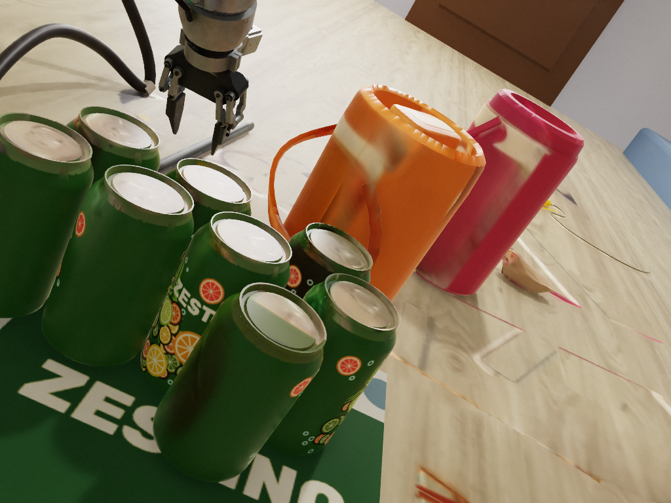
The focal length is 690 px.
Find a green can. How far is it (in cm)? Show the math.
Position in the image: (98, 313)
Endpoints: (83, 363), (155, 171)
Apparent size = √((155 - 83)² + (363 - 171)²) = 205 px
Actual size ≈ 12.8 cm
Depth = focal length × actual size / apparent size = 690 × 12.8 / 205 = 43.1 cm
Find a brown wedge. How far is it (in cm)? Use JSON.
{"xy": [517, 263], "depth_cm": 106.9}
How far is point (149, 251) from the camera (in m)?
0.401
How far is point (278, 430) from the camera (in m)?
0.446
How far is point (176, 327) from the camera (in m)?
0.431
